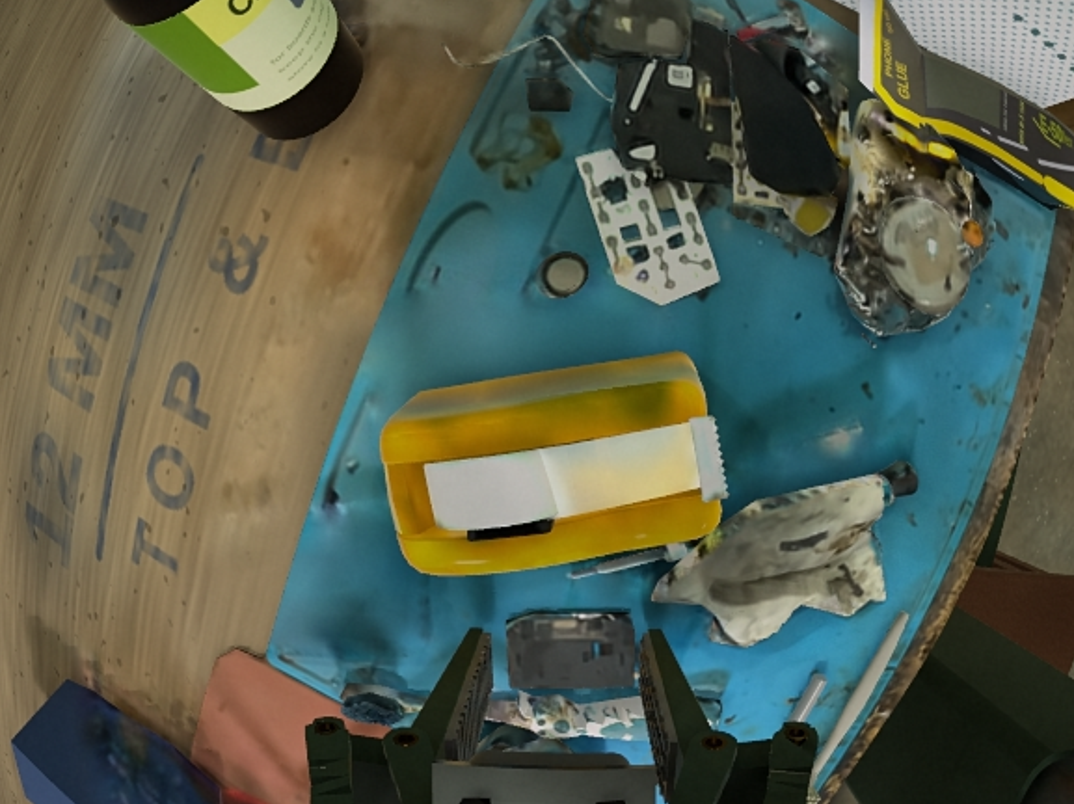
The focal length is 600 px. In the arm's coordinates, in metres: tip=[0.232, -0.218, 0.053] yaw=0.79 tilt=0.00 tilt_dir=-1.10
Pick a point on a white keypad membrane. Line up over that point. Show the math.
White keypad membrane: pixel (667, 259)
Where the gripper would land: (566, 642)
Offset right in the picture ≈ 0.035 m
Offset up in the picture ≈ 0.139 m
Picture right, in the arm's axes = (cos(yaw), sin(yaw)) = (cos(0.79), sin(0.79)) = (0.704, 0.710)
Picture up, in the arm's axes = (-sin(yaw), cos(yaw)) = (-0.710, 0.704)
Move = offset right × picture right + offset up × picture up = 0.035 × (0.704, 0.710) + 0.139 × (-0.710, 0.704) = (-0.074, 0.123) m
Goal = tip + move = (0.232, -0.218) + (-0.074, 0.123) = (0.158, -0.095) m
Length of the move = √((-0.074)² + 0.123²) = 0.144 m
Already lined up (within 0.02 m)? 0.144 ≥ 0.02, so no
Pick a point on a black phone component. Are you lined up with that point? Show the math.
Black phone component: pixel (676, 144)
Where the gripper would land: (566, 642)
Offset right in the picture ≈ 0.040 m
Offset up in the picture ≈ 0.182 m
Picture right, in the arm's axes = (cos(yaw), sin(yaw)) = (cos(0.79), sin(0.79)) = (0.704, 0.710)
Picture up, in the arm's axes = (-sin(yaw), cos(yaw)) = (-0.710, 0.704)
Move = offset right × picture right + offset up × picture up = 0.040 × (0.704, 0.710) + 0.182 × (-0.710, 0.704) = (-0.101, 0.157) m
Goal = tip + move = (0.232, -0.218) + (-0.101, 0.157) = (0.131, -0.061) m
Length of the move = √((-0.101)² + 0.157²) = 0.187 m
Lined up (within 0.02 m)? 0.187 ≥ 0.02, so no
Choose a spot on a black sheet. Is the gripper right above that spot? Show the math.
Black sheet: pixel (806, 160)
Where the gripper would land: (566, 642)
Offset right in the picture ≈ 0.089 m
Offset up in the picture ≈ 0.178 m
Picture right, in the arm's axes = (cos(yaw), sin(yaw)) = (cos(0.79), sin(0.79)) = (0.704, 0.710)
Picture up, in the arm's axes = (-sin(yaw), cos(yaw)) = (-0.710, 0.704)
Move = offset right × picture right + offset up × picture up = 0.089 × (0.704, 0.710) + 0.178 × (-0.710, 0.704) = (-0.064, 0.189) m
Goal = tip + move = (0.232, -0.218) + (-0.064, 0.189) = (0.168, -0.029) m
Length of the move = √((-0.064)² + 0.189²) = 0.200 m
Lined up (within 0.02 m)? 0.200 ≥ 0.02, so no
